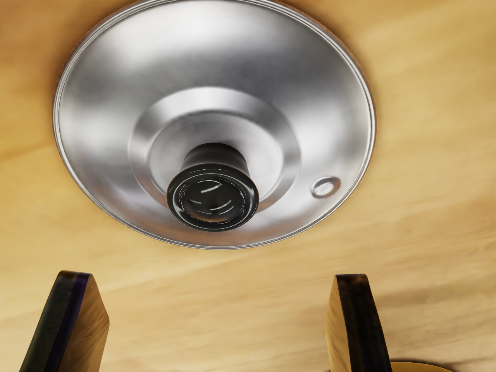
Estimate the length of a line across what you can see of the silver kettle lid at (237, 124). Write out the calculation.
Actual span ≈ 9.4 cm
Edges: (51, 124), (377, 124)
Span in pixels = 377 − 51 = 326 px
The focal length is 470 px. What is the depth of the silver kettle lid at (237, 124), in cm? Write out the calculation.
Depth = focal length × actual span ÷ span in pixels = 470 × 9.4 ÷ 326 = 13.6 cm
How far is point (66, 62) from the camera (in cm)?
12.1
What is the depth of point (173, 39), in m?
0.114
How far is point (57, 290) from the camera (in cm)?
9.5
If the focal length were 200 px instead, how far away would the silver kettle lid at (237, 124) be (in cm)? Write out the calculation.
Depth = focal length × actual span ÷ span in pixels = 200 × 9.4 ÷ 326 = 5.8 cm
